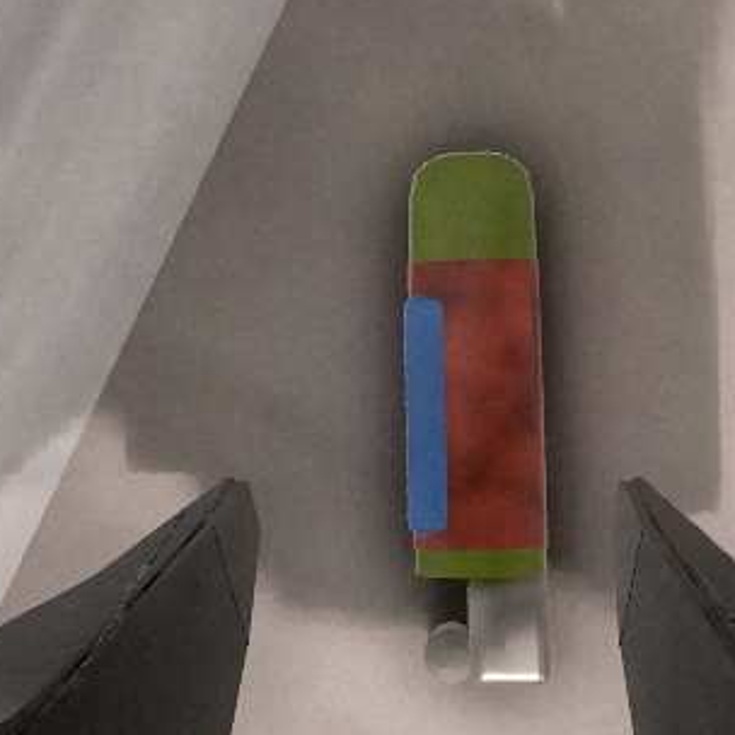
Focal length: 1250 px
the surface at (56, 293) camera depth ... 18.3 cm
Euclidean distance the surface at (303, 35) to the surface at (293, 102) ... 1.2 cm
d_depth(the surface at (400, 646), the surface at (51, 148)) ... 3.7 cm
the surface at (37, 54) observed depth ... 15.3 cm
